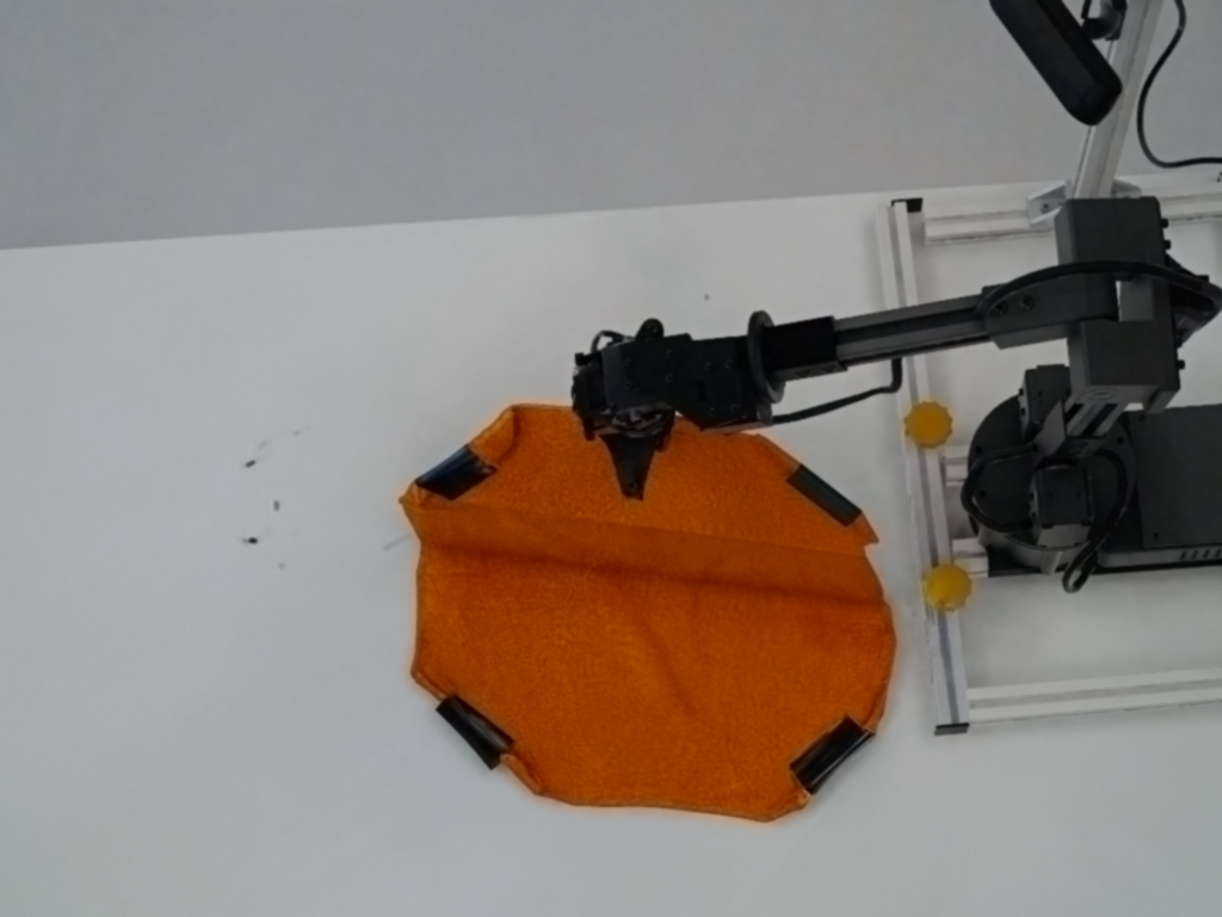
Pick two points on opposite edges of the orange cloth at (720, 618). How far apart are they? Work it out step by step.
Real span ≈ 29.5 cm
Edges: (416, 592), (894, 634)
Apparent span = √((894 − 416)² + (634 − 592)²) = 480 px
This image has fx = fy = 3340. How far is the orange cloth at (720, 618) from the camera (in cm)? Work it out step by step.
Distance = focal length × real span / apparent span = 3340 × 29.5 / 480 = 205.3 cm
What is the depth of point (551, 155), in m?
2.951
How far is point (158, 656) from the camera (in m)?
2.059
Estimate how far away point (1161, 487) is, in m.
2.009
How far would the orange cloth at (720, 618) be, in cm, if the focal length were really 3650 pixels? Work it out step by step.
Distance = focal length × real span / apparent span = 3650 × 29.5 / 480 = 224.3 cm
